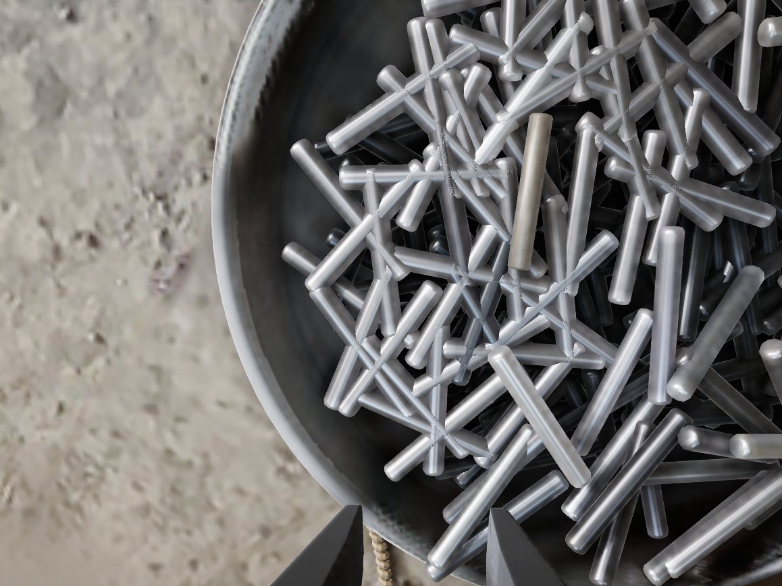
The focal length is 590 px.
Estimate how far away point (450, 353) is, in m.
0.193
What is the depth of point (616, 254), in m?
0.204
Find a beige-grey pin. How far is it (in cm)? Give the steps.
Pixel: (531, 169)
Opposite edges: (517, 269), (541, 112)
Size in pixels = sqrt((541 - 517)**2 + (269 - 112)**2) = 159 px
Real size ~ 4.6 cm
Depth = focal length * real size / size in pixels = 590 * 4.6 / 159 = 17.1 cm
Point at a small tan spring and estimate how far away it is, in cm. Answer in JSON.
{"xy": [381, 566], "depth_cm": 23.4}
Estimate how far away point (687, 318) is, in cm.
19.4
